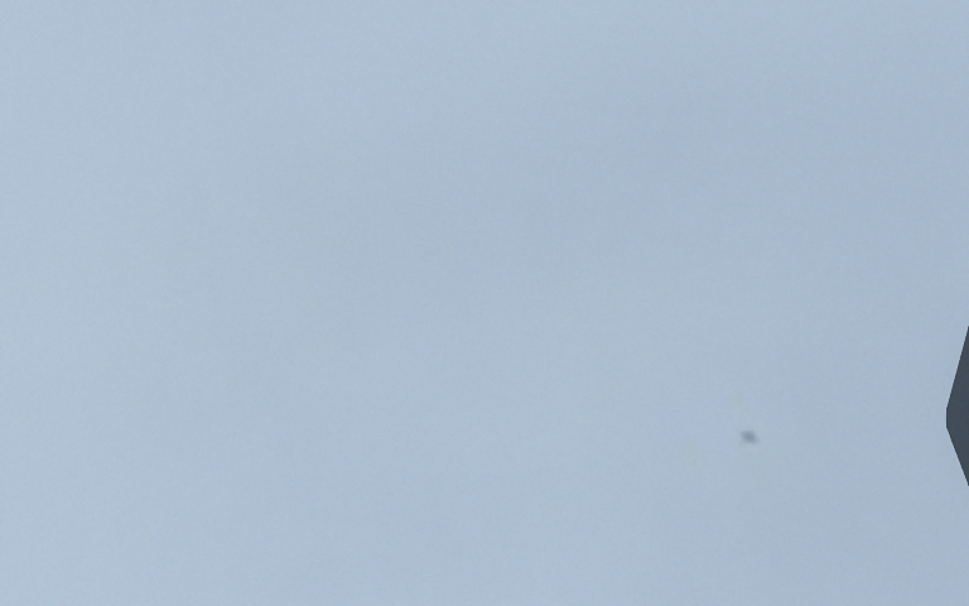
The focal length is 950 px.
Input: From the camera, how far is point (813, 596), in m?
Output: 0.167
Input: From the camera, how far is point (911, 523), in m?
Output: 0.169
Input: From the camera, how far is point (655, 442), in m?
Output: 0.187
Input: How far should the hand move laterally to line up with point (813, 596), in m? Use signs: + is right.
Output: 0.060
